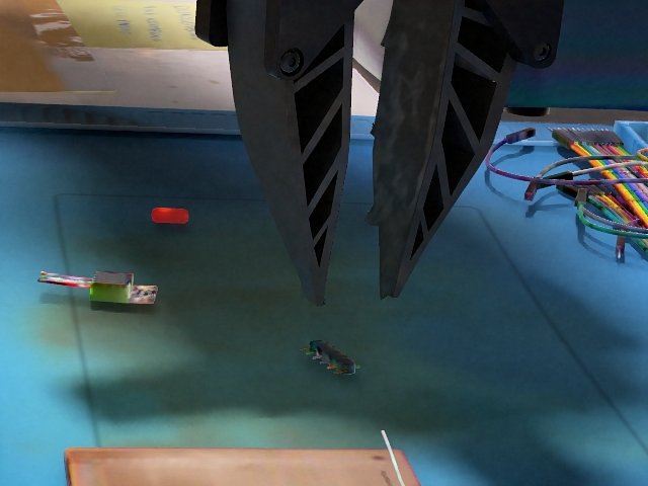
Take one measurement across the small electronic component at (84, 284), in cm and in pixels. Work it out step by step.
Actual size ≈ 2.9 cm
Edges: (37, 281), (157, 289)
Size in pixels = √((157 − 37)² + (289 − 281)²) = 120 px
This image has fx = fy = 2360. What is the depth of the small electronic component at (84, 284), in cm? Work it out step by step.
Depth = focal length × actual size ÷ size in pixels = 2360 × 2.9 ÷ 120 = 57.0 cm
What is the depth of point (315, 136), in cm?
50.0
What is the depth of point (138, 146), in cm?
70.1
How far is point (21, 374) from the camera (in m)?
0.524
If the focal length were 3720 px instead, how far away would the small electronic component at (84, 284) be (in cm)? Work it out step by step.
Depth = focal length × actual size ÷ size in pixels = 3720 × 2.9 ÷ 120 = 89.9 cm
